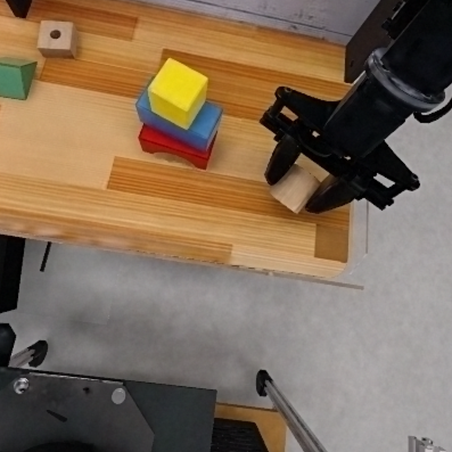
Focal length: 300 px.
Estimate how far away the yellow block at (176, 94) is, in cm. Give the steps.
Actual size ~ 3.8 cm
Edges: (164, 118), (190, 68)
Size in pixels = sqrt((190 - 164)**2 + (118 - 68)**2) = 56 px
Depth = focal length * actual size / size in pixels = 300 * 3.8 / 56 = 20.4 cm
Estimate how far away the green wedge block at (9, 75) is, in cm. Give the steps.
Actual size ~ 3.6 cm
Edges: (6, 97), (12, 58)
Size in pixels = sqrt((12 - 6)**2 + (97 - 58)**2) = 39 px
Depth = focal length * actual size / size in pixels = 300 * 3.6 / 39 = 27.7 cm
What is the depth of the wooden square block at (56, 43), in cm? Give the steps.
Actual size ~ 3.3 cm
Edges: (56, 57), (58, 21)
Size in pixels = sqrt((58 - 56)**2 + (57 - 21)**2) = 36 px
Depth = focal length * actual size / size in pixels = 300 * 3.3 / 36 = 27.5 cm
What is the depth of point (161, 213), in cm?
26.0
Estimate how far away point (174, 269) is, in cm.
76.8
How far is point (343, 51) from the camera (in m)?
0.320
